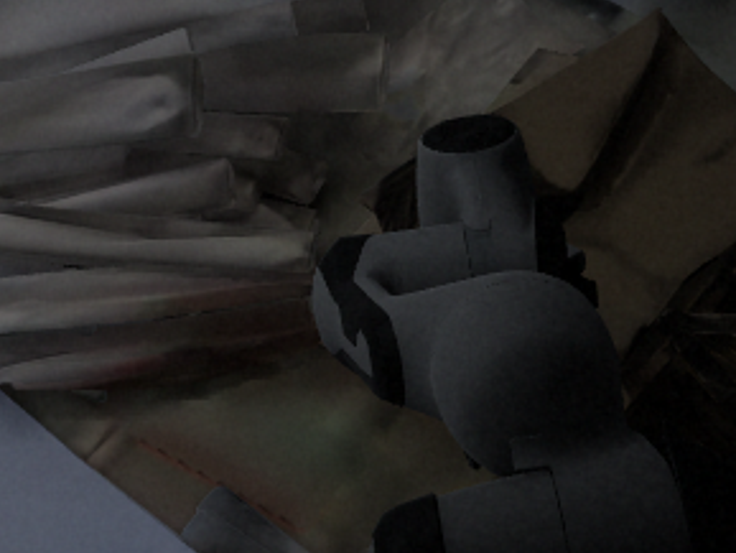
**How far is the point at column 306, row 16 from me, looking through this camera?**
2.24 metres

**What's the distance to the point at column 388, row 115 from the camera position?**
2.19 metres

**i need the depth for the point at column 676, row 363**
1.81 metres

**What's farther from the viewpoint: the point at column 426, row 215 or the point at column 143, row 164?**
The point at column 143, row 164

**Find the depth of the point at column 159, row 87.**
1.96 metres

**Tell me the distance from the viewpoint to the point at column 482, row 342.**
1.17 metres

